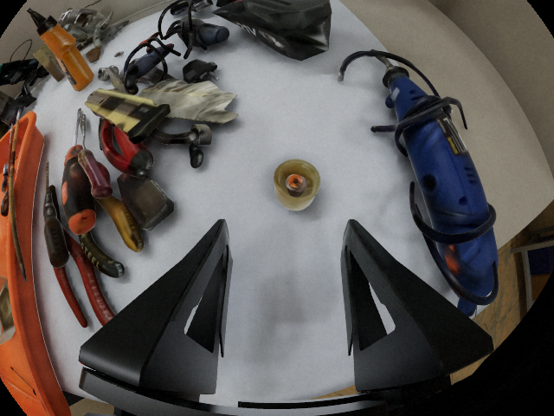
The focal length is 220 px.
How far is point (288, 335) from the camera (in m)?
0.13
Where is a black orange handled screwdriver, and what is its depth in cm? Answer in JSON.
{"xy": [78, 181], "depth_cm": 12.6}
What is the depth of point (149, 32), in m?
0.23
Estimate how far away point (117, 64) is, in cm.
20.7
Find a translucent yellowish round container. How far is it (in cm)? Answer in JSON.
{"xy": [280, 181], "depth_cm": 15.5}
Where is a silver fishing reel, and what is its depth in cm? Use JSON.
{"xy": [97, 31], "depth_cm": 19.7}
